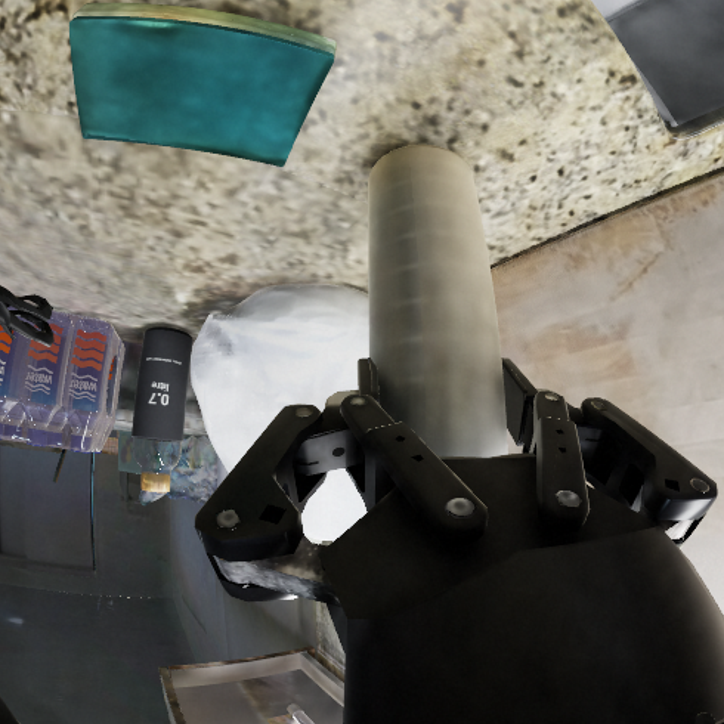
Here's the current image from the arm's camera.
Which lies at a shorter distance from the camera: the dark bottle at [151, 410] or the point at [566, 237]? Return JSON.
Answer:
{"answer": "point at [566, 237]"}
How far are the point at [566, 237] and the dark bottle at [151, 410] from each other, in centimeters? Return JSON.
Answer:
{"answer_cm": 49.0}
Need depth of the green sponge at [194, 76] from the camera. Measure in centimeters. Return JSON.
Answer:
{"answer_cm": 11.4}
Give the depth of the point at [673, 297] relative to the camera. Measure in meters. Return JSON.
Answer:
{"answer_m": 0.181}
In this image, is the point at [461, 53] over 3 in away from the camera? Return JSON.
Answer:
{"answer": true}
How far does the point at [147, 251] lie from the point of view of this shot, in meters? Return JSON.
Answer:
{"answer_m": 0.278}
